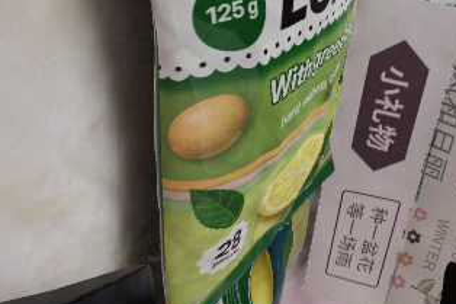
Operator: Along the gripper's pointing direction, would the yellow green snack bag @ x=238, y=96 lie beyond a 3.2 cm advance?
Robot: Yes
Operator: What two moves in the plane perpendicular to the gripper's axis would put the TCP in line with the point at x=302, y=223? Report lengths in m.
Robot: Move the gripper 0.008 m to the right and 0.060 m down.
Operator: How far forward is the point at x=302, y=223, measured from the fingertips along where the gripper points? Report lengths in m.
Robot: Around 0.172 m to go.
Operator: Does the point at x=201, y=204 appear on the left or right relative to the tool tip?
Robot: From what I can see, left.
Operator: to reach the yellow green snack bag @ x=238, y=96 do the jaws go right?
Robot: No
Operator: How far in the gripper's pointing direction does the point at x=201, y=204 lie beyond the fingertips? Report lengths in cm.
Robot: Still 5.7 cm.
